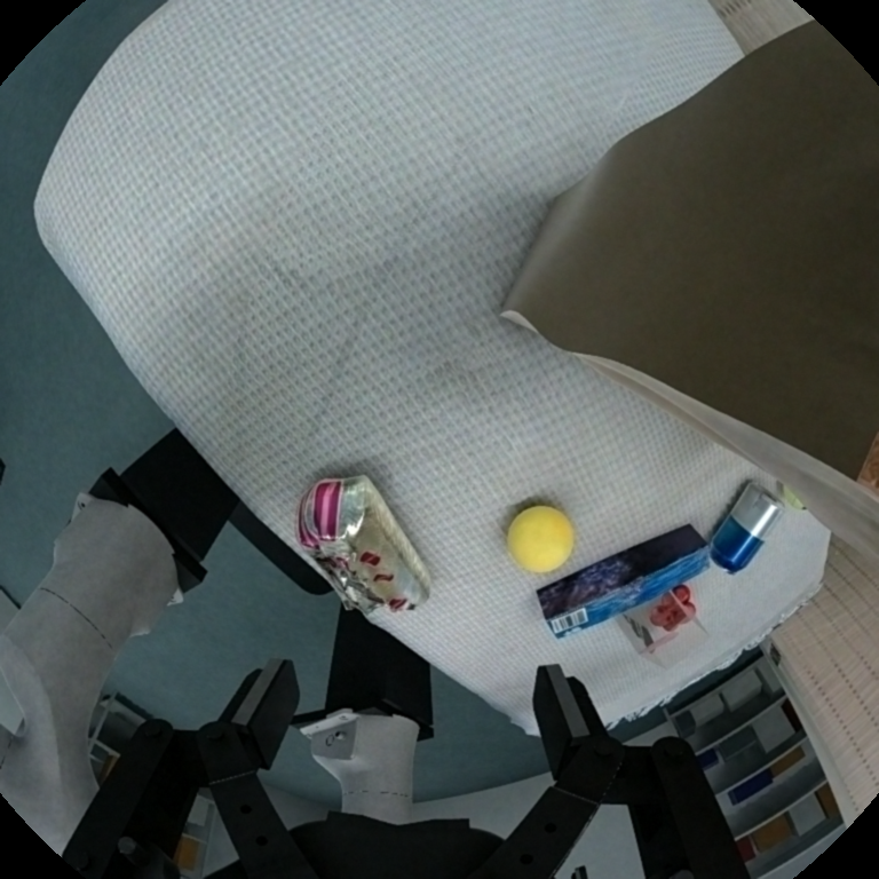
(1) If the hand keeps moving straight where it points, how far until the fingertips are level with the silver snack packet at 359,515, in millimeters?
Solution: 175 millimeters
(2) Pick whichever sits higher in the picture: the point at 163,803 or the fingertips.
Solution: the fingertips
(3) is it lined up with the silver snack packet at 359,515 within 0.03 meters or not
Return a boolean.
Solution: false
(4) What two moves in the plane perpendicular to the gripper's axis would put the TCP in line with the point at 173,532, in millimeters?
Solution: left: 298 millimeters and down: 48 millimeters
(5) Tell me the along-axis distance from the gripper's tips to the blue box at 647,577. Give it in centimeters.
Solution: 23.8 centimeters
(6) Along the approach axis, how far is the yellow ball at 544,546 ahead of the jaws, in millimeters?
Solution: 197 millimeters
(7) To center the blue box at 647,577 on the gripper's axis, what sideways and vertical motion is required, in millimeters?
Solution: right: 238 millimeters and down: 92 millimeters
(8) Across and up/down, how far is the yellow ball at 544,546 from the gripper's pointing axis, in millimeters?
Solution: right: 100 millimeters and down: 28 millimeters
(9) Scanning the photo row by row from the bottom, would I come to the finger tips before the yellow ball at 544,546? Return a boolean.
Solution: true
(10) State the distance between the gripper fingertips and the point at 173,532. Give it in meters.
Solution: 0.387 meters
